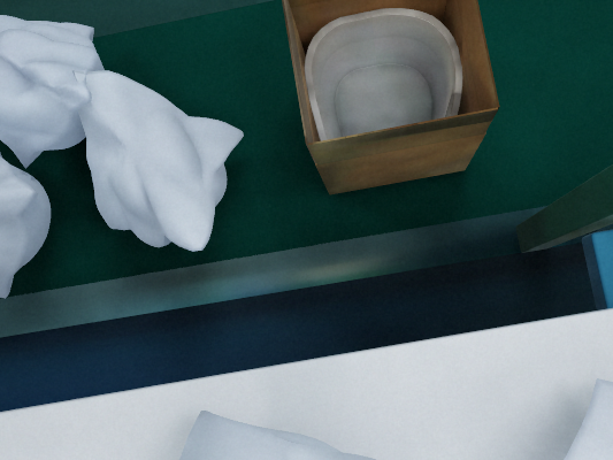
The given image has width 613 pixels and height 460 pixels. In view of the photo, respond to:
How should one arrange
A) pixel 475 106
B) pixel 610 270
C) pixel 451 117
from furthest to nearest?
pixel 475 106 → pixel 451 117 → pixel 610 270

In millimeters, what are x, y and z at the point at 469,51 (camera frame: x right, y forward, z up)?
(166, 716, 182)

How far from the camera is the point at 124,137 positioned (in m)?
0.77

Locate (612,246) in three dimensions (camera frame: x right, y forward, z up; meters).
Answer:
(0.226, 0.521, -0.012)

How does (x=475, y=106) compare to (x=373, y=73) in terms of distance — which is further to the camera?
(x=373, y=73)

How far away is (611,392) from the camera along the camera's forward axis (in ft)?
1.43

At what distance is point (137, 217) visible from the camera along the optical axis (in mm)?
802

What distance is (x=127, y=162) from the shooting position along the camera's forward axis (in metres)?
0.78

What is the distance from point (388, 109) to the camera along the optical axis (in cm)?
89.0

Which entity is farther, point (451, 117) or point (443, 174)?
point (443, 174)

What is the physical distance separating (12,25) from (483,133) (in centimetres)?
57.1

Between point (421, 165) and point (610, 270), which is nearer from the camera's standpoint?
point (610, 270)

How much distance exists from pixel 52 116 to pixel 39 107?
17 millimetres

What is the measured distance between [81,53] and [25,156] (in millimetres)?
164

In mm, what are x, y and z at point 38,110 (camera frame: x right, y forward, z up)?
(-310, 807, 138)

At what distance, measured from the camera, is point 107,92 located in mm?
777

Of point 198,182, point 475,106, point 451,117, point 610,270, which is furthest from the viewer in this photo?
point 198,182

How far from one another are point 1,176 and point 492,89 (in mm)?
562

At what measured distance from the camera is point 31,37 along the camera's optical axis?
0.81 m

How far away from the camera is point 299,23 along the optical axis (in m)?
0.80

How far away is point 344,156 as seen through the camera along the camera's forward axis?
0.72 metres

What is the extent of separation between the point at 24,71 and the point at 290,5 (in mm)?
312

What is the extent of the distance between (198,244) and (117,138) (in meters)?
0.16
